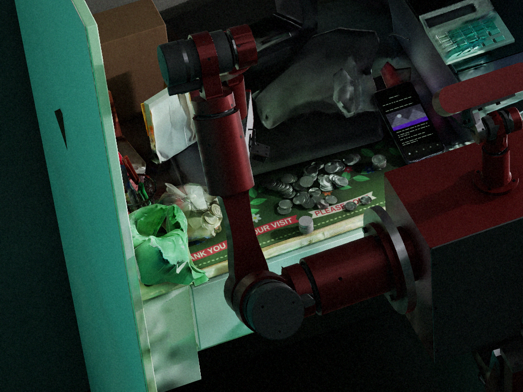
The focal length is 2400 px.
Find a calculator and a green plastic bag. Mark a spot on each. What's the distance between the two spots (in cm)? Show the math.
Calculator: pixel (458, 42), depth: about 426.2 cm
Green plastic bag: pixel (160, 262), depth: about 406.6 cm
Gap across the image: about 64.4 cm
Depth gap = 426.2 - 406.6 = 19.6 cm
Distance = sqrt(gap across the image^2 + depth gap^2) = sqrt(64.4^2 + 19.6^2) = 67.3 cm
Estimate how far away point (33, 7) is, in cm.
415.3
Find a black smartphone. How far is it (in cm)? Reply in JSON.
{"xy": [401, 97], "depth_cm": 437.3}
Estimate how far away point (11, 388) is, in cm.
511.1
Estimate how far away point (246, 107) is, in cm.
407.3
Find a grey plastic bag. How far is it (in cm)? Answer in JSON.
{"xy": [340, 58], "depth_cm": 439.8}
